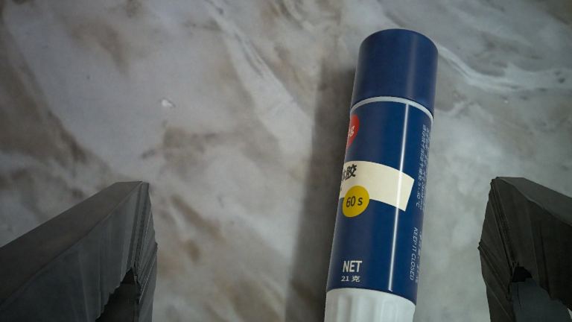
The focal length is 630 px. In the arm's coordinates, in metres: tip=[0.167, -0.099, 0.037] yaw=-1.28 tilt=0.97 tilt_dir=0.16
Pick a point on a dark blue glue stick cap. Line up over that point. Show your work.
Dark blue glue stick cap: at (404, 67)
Going straight down, the gripper lands at: (235, 314)
Error right in the image ≈ 0.046 m
Error up in the image ≈ 0.071 m
Image right, in the arm's axes = (cos(yaw), sin(yaw)) = (cos(-1.28), sin(-1.28)) = (0.287, -0.958)
Image up, in the arm's axes = (-sin(yaw), cos(yaw)) = (0.958, 0.287)
Move = error right * image right + error up * image up = 0.046 * (0.287, -0.958) + 0.071 * (0.958, 0.287) = (0.081, -0.024) m
Target = tip + move = (0.167, -0.099) + (0.081, -0.024) = (0.248, -0.123) m
Distance to move = sqrt(0.081^2 + (-0.024)^2) = 0.084 m
Lined up before the move (within 0.02 m)? 0.084 >= 0.02, so no
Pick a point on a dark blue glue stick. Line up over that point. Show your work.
Dark blue glue stick: at (355, 276)
Going straight down, the gripper lands at: (235, 314)
Error right in the image ≈ 0.029 m
Error up in the image ≈ 0.007 m
Image right, in the arm's axes = (cos(yaw), sin(yaw)) = (cos(-1.28), sin(-1.28)) = (0.287, -0.958)
Image up, in the arm's axes = (-sin(yaw), cos(yaw)) = (0.958, 0.287)
Move = error right * image right + error up * image up = 0.029 * (0.287, -0.958) + 0.007 * (0.958, 0.287) = (0.015, -0.026) m
Target = tip + move = (0.167, -0.099) + (0.015, -0.026) = (0.182, -0.125) m
Distance to move = sqrt(0.015^2 + (-0.026)^2) = 0.030 m
Lined up before the move (within 0.02 m)? 0.030 >= 0.02, so no
